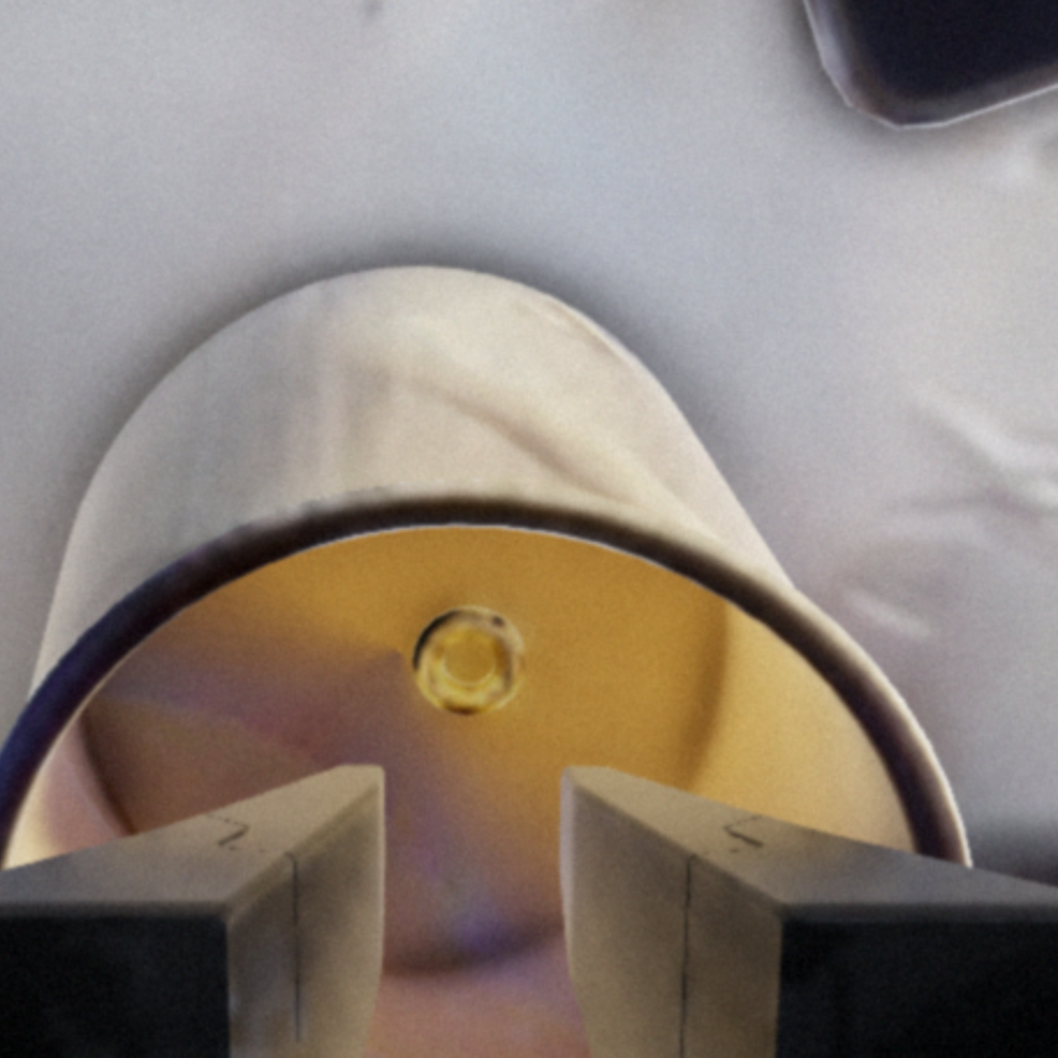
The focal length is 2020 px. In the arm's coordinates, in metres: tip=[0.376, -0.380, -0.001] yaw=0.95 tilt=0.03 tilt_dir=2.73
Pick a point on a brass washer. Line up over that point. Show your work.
Brass washer: pixel (436, 640)
Going straight down, the gripper lands at: (465, 637)
Offset right in the picture: about -0.003 m
Offset up in the picture: about -0.001 m
Picture right, in the arm's axes = (cos(yaw), sin(yaw)) = (cos(0.95), sin(0.95)) = (0.582, 0.813)
Picture up, in the arm's axes = (-sin(yaw), cos(yaw)) = (-0.813, 0.582)
Move = offset right * picture right + offset up * picture up = -0.003 * (0.582, 0.813) + (-0.001) * (-0.813, 0.582) = (-0.001, -0.003) m
Target = tip + move = (0.376, -0.380) + (-0.001, -0.003) = (0.375, -0.383) m
Length of the move = sqrt((-0.001)^2 + (-0.003)^2) = 0.003 m
Lined up before the move (within 0.02 m)? 0.003 < 0.02, so yes
